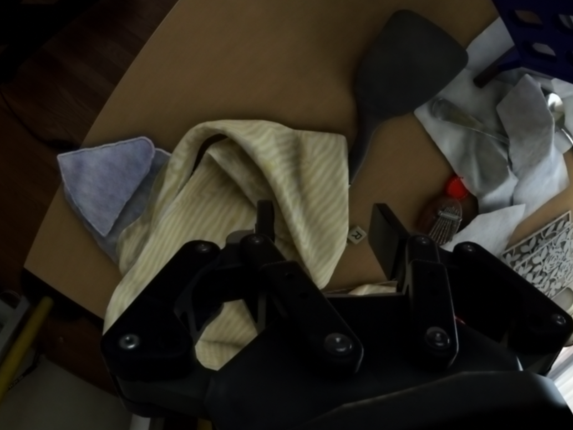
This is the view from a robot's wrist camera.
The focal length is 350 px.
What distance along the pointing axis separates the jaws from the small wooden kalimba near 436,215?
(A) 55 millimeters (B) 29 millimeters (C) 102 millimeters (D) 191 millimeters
D
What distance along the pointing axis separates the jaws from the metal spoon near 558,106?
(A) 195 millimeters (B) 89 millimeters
A
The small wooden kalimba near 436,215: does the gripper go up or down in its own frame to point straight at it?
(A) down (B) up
A
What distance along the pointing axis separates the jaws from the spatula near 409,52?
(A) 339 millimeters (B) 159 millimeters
B
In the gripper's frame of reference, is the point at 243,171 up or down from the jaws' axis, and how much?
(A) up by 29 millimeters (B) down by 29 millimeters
B
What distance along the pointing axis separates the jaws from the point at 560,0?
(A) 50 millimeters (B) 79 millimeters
A
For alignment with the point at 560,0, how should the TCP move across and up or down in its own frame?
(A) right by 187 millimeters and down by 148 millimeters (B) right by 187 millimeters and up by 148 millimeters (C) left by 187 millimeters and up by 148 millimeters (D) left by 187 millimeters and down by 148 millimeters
B
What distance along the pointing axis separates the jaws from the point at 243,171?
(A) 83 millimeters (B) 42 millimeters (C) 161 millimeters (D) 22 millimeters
C
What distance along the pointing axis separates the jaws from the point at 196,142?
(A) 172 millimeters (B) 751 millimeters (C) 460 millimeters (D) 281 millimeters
A
